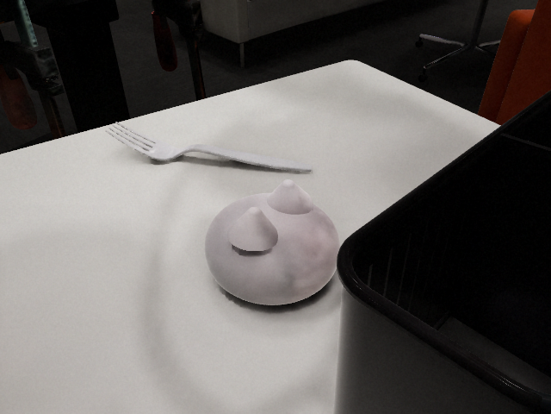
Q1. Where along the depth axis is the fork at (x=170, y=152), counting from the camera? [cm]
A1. 35.5 centimetres

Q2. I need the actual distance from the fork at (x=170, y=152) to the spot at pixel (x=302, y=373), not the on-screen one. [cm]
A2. 21.4 centimetres

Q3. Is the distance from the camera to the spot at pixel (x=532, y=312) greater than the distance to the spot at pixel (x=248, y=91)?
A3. no

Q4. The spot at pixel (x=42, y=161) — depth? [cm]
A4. 34.9 centimetres

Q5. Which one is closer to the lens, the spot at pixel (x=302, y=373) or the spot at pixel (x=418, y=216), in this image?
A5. the spot at pixel (x=418, y=216)

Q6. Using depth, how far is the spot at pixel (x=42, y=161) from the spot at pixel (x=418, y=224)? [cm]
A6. 31.3 centimetres

